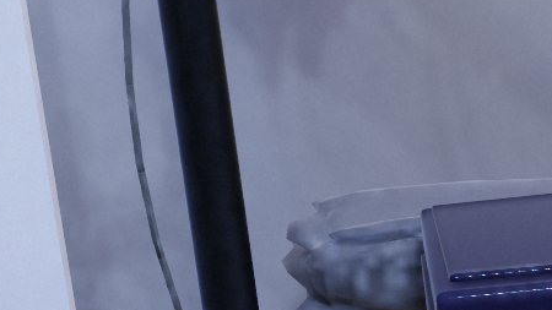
> which is deeper pixel 362,304 or pixel 285,168
pixel 285,168
> Depth-wise, pixel 248,283 or pixel 243,107: which comes first?
Pixel 248,283 is closer.
> For pixel 52,227 and pixel 281,119, whose distance to the camera is larger?
Pixel 281,119 is the more distant one.
> Estimate the camera's range to pixel 92,147. [feet]
The depth is 4.2 feet.
